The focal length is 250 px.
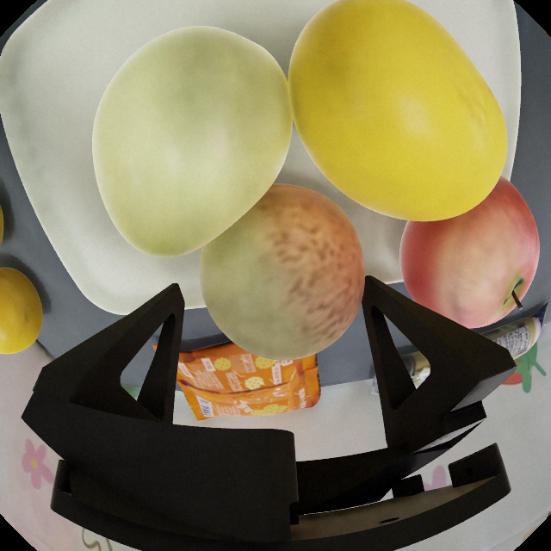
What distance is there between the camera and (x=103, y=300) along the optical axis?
0.165m

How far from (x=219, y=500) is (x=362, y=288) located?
9.5 centimetres

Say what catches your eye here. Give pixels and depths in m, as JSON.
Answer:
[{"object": "pale green fruit", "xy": [162, 123], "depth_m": 0.044}, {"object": "peach", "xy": [289, 255], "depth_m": 0.084}, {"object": "yellow fruit", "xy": [388, 98], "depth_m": 0.042}]

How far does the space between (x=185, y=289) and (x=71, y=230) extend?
3.80 inches

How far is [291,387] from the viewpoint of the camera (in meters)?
0.225

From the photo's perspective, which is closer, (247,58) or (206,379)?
(247,58)

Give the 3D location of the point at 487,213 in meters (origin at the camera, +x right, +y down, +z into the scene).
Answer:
(0.089, -0.026, 0.077)

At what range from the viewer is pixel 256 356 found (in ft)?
0.644

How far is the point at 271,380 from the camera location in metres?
0.211

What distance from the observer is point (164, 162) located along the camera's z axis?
0.049m

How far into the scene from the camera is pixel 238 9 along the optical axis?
0.065 meters

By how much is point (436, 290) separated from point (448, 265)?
0.046 ft

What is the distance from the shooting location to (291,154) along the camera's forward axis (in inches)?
4.50

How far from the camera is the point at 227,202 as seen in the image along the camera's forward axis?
0.213 feet

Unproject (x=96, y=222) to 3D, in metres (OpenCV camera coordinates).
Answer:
(-0.115, -0.034, 0.131)

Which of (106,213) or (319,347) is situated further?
(106,213)

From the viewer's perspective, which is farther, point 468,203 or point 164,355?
point 164,355
